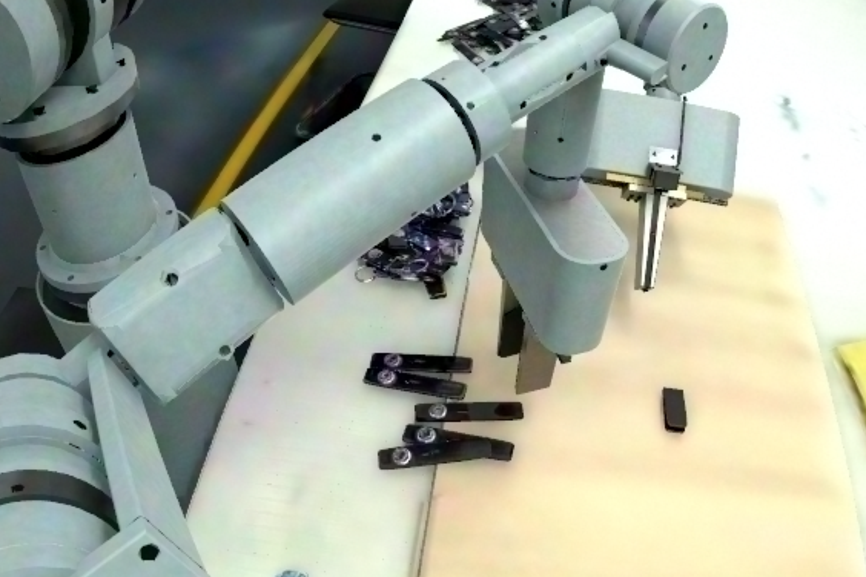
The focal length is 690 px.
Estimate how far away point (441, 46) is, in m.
1.06
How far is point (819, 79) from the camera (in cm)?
118.9
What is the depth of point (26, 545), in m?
0.13
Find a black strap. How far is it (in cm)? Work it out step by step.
Pixel: (464, 451)
Opposite edges: (377, 460), (491, 446)
Size in the image = √((491 - 377)² + (460 - 446)²) = 115 px
Real size ≈ 9.4 cm
Depth = focal length · real size / size in the image = 690 · 9.4 / 115 = 56.4 cm
